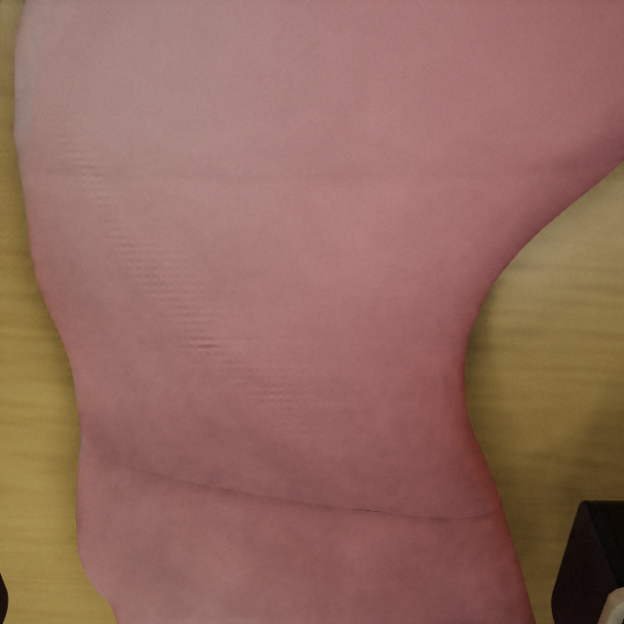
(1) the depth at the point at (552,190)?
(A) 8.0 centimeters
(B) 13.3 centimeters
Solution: A
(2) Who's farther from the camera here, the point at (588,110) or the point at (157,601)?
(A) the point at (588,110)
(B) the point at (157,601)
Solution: B
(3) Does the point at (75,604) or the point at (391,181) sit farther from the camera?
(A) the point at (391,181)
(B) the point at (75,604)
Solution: B
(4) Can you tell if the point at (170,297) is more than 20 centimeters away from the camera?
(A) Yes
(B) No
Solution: B
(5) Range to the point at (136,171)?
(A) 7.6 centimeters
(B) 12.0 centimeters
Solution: A
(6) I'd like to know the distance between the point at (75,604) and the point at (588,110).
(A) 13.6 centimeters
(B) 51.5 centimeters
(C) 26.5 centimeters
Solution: A
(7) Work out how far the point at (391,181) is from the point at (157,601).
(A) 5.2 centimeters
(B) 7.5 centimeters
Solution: B
